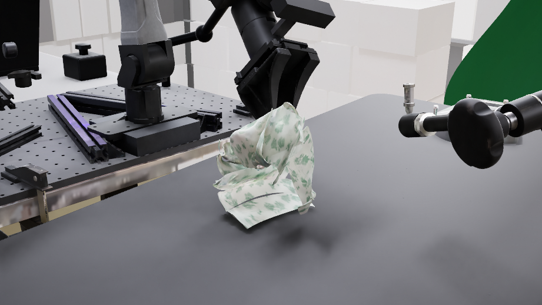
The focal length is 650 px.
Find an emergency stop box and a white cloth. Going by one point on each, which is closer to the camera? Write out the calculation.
Emergency stop box: pixel (85, 63), depth ≈ 162.7 cm
White cloth: pixel (258, 147), depth ≈ 84.6 cm
Depths: 84.6 < 162.7
Answer: white cloth
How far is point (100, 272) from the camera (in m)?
0.786
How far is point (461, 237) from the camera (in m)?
0.898
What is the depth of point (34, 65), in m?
1.713
